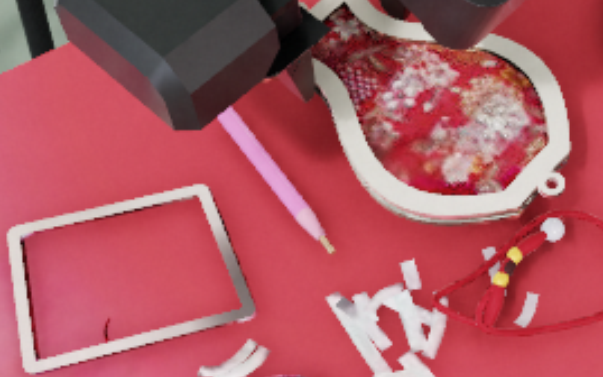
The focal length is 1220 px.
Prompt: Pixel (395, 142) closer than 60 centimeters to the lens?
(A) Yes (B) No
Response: (A)

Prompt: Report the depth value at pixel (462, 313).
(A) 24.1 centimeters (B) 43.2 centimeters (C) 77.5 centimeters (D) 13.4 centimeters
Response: (B)

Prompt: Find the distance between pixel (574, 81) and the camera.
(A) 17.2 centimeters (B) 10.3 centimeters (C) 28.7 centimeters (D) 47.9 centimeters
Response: (D)

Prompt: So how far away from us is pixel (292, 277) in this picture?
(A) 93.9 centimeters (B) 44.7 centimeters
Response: (B)

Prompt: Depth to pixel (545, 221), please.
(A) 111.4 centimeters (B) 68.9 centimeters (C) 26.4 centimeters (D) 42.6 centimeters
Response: (D)

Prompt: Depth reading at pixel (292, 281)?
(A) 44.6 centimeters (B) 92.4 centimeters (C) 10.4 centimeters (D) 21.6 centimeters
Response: (A)

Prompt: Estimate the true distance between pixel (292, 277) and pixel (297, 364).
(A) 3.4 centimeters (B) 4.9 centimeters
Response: (A)

